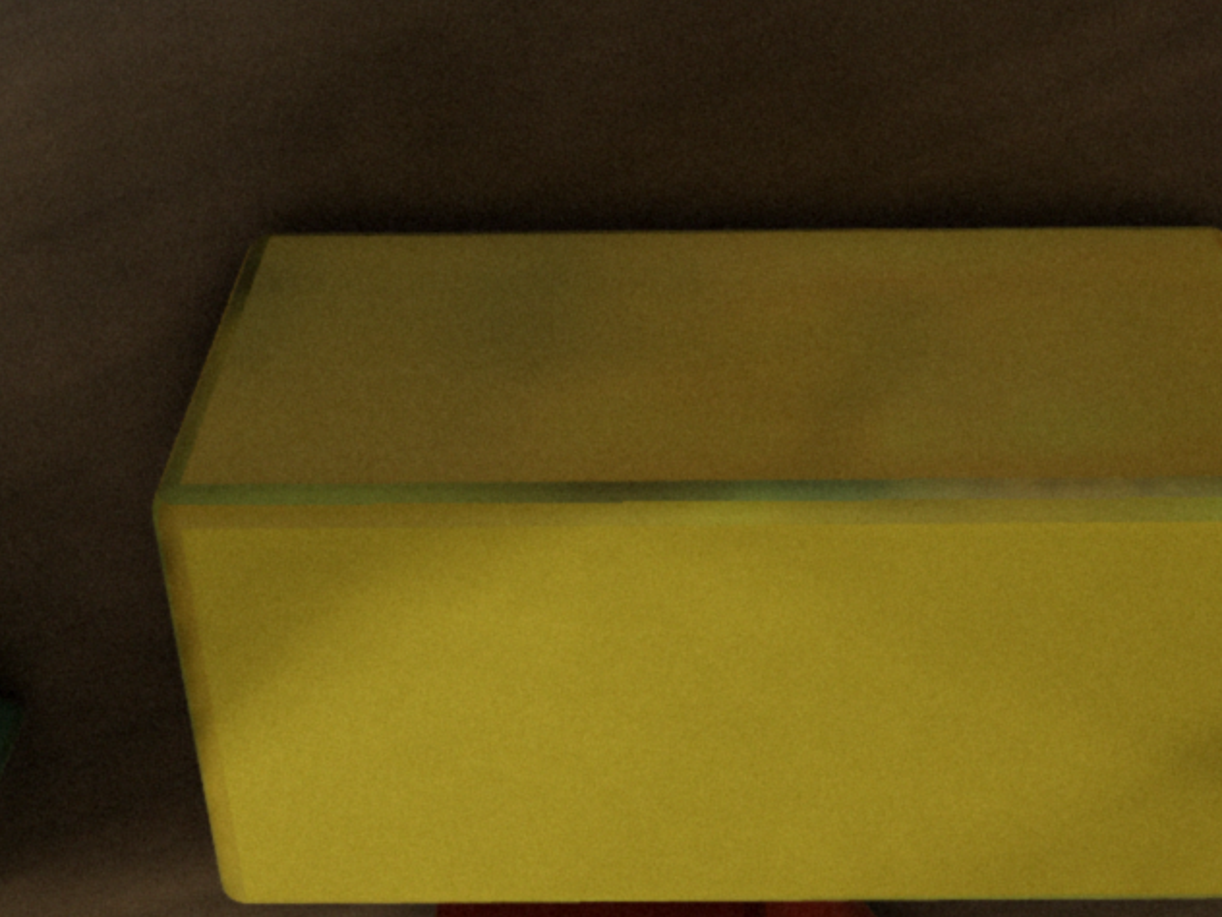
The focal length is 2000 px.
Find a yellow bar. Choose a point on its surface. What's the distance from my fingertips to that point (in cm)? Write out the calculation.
Where the fingertips would meet: at (732, 773), depth ≈ 10.4 cm
Yellow bar: at (621, 674), depth ≈ 10.6 cm
Forward = object depth − fingertip depth = 10.6 − 10.4 = 0.2 cm
Right of the fingertips ≈ -0.6 cm
Down from the fingertips ≈ -0.5 cm
Total distance = √(forward² + right² + down²) = √(0.2² + (-0.6)² + (-0.5)²) = 0.8 cm
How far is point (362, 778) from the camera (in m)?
0.109
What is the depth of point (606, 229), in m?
0.125
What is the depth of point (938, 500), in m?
0.100
